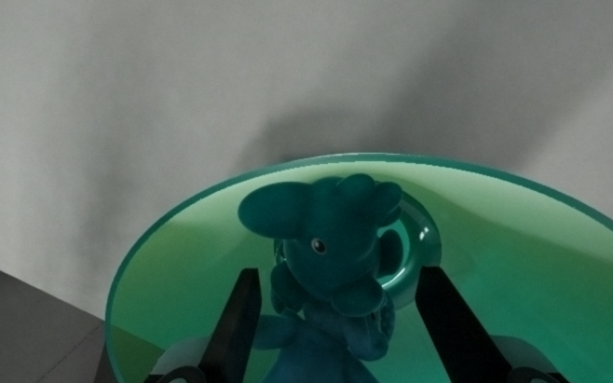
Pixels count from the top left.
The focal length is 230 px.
- the dark teal animal toy at (347,244) to pixel (70,338) dist: 145.7 cm.
- sensor-to-pixel (357,15) distance: 10.1 cm.
- pixel (199,93) to pixel (167,122) dist: 2.7 cm.
- line length pixel (386,239) to pixel (197,123): 11.5 cm.
- camera-nearest of pixel (153,106) and the dark teal animal toy at (347,244): The dark teal animal toy at (347,244).
